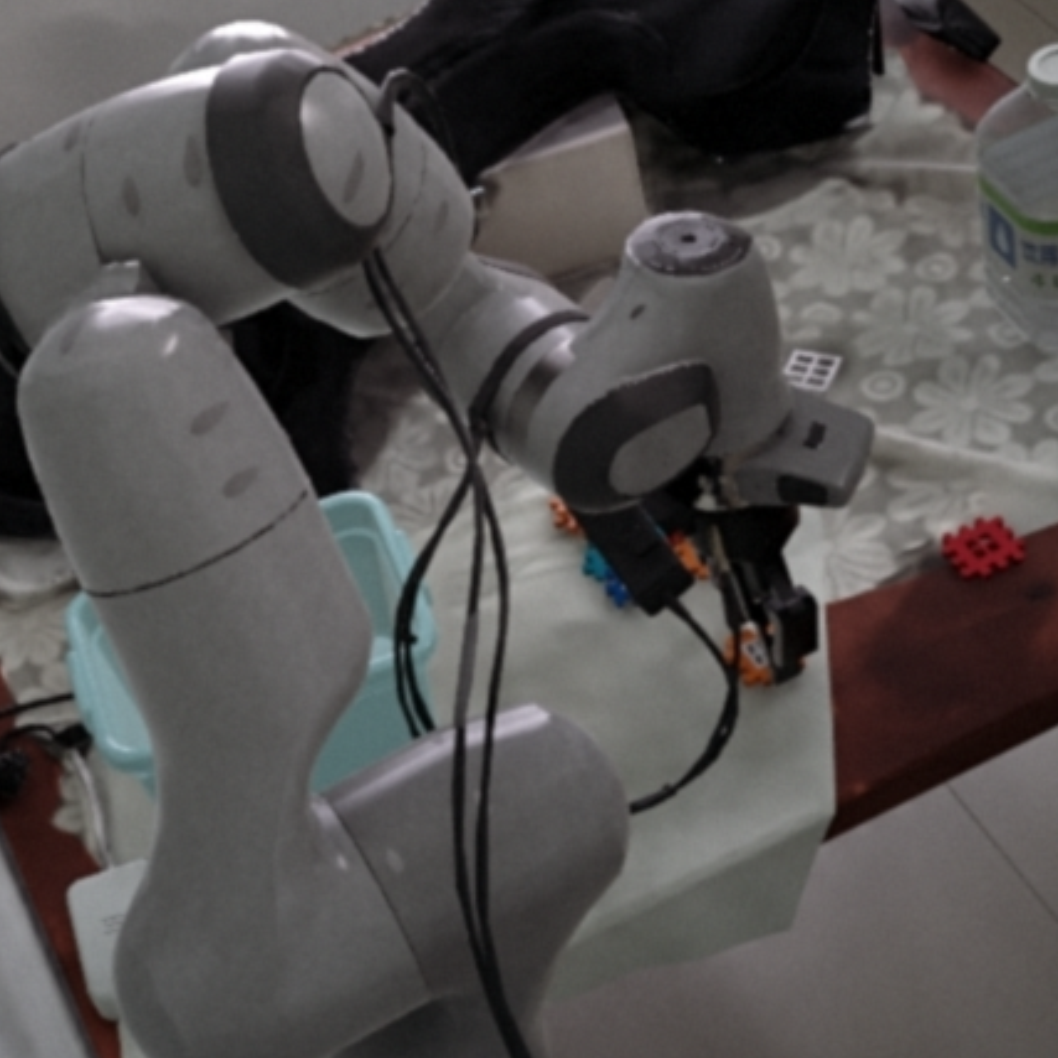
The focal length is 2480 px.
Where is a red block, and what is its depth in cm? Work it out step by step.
Pixel: (967, 558)
Edges: (951, 562), (1013, 534)
Apparent size = sqrt((1013 - 951)^2 + (562 - 534)^2) = 68 px
Actual size ≈ 4.8 cm
Depth = focal length * actual size / apparent size = 2480 * 4.8 / 68 = 175.1 cm
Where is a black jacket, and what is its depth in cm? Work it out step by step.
Pixel: (590, 11)
Edges: (352, 50), (879, 0)
Apparent size = sqrt((879 - 352)^2 + (50 - 0)^2) = 529 px
Actual size ≈ 41.9 cm
Depth = focal length * actual size / apparent size = 2480 * 41.9 / 529 = 196.4 cm
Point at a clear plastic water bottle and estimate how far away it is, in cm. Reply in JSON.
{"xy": [1039, 236], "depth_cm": 169.8}
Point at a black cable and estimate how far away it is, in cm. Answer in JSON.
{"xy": [18, 761], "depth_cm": 172.2}
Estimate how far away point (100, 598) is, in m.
1.06
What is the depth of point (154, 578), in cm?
104.0
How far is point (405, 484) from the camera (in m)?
1.85
